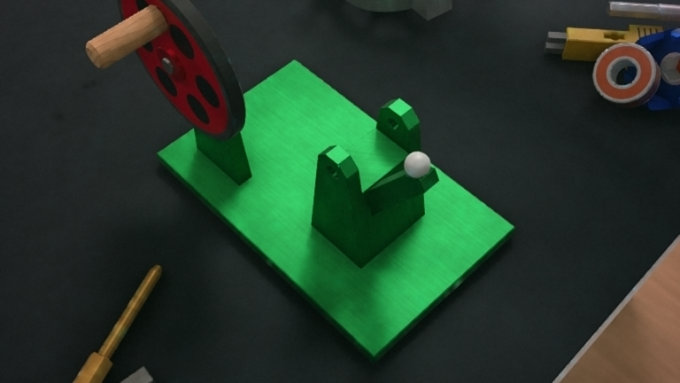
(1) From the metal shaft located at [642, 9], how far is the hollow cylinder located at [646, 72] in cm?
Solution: roughly 6.6 cm
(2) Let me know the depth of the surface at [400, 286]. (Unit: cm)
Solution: roughly 51.4 cm
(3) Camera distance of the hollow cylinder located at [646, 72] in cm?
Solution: roughly 58.4 cm
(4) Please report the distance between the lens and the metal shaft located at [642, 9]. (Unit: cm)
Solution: roughly 62.1 cm
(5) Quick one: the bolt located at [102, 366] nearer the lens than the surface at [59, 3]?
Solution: yes
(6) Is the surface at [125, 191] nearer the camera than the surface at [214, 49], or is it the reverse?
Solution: the surface at [214, 49]
